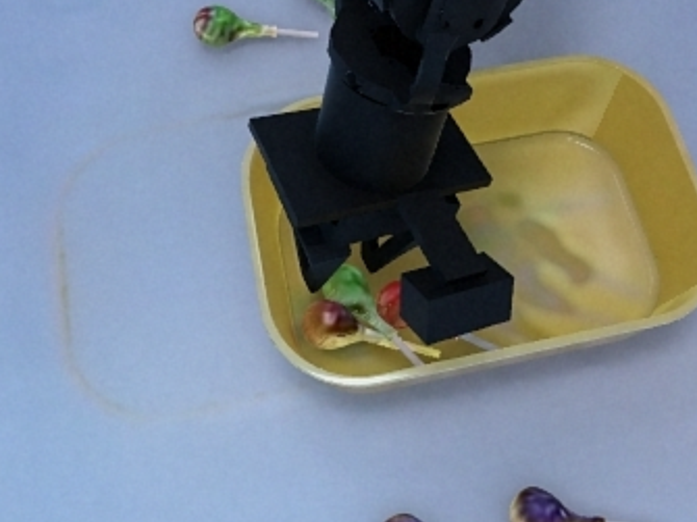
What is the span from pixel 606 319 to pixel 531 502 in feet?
0.38

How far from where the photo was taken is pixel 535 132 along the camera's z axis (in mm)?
547

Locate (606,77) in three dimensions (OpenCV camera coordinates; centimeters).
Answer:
(15.1, -10.7, 50.3)

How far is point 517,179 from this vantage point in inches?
21.26

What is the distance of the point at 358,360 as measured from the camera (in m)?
0.50

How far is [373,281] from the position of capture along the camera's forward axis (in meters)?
0.52

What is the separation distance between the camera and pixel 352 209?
401 millimetres

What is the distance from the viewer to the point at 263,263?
1.497 ft

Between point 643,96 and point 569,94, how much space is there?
46mm

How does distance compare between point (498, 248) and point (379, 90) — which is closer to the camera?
point (379, 90)

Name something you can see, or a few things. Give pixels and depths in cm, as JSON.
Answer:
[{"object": "green lollipop", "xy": [348, 292], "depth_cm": 48.9}, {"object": "dark red lollipop", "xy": [340, 331], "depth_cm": 48.2}]

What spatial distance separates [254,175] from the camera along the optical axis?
1.584 feet

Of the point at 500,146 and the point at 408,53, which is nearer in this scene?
the point at 408,53

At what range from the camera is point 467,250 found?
37.8 centimetres

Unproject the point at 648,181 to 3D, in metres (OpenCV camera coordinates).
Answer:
(0.176, -0.046, 0.509)

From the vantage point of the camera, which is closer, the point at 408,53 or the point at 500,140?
the point at 408,53

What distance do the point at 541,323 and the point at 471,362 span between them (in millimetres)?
92

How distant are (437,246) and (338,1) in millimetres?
116
